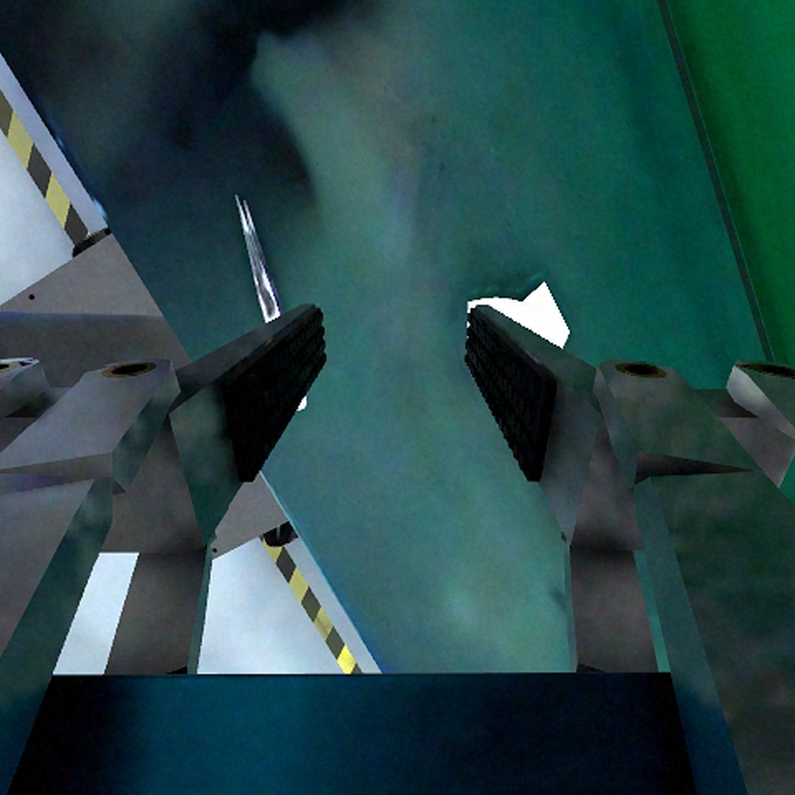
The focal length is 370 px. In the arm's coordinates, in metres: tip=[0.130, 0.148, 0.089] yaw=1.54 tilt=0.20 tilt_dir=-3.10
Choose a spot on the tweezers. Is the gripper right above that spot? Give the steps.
Tweezers: pixel (259, 269)
Going straight down, the gripper lands at: (400, 329)
Offset right in the picture: about -0.082 m
Offset up in the picture: about 0.034 m
Picture right, in the arm's axes = (cos(yaw), sin(yaw)) = (cos(1.54), sin(1.54)) = (0.031, 1.000)
Picture up, in the arm's axes = (-sin(yaw), cos(yaw)) = (-1.000, 0.031)
Move = offset right * picture right + offset up * picture up = -0.082 * (0.031, 1.000) + 0.034 * (-1.000, 0.031) = (-0.037, -0.081) m
Goal = tip + move = (0.130, 0.148) + (-0.037, -0.081) = (0.093, 0.067) m
Distance to move = sqrt((-0.037)^2 + (-0.081)^2) = 0.089 m
Lined up (within 0.02 m)? 0.089 >= 0.02, so no
